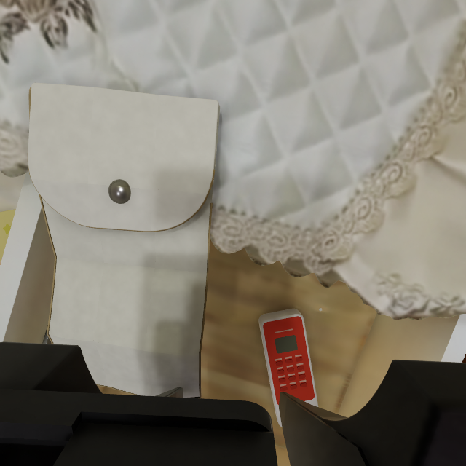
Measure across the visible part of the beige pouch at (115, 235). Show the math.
Physical span ≈ 17.4 cm
Endpoints: (105, 387), (125, 91)
Span in the image = √((125 - 105)² + (387 - 91)²) = 297 px
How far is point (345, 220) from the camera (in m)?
0.133
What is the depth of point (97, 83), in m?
0.124
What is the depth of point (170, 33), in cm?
12.3
